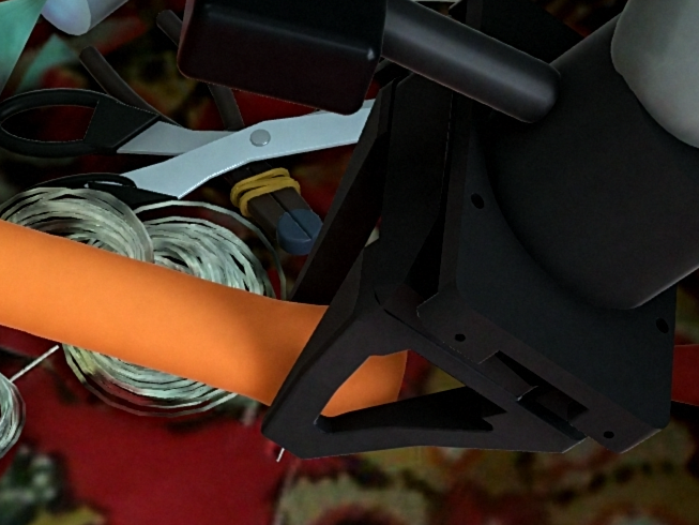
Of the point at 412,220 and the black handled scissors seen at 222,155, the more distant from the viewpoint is the black handled scissors seen at 222,155.
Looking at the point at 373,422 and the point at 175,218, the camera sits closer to the point at 373,422.
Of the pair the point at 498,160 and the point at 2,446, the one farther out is the point at 2,446.
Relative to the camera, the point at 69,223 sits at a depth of 117.8 centimeters.
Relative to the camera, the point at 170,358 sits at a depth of 101.9 centimeters.
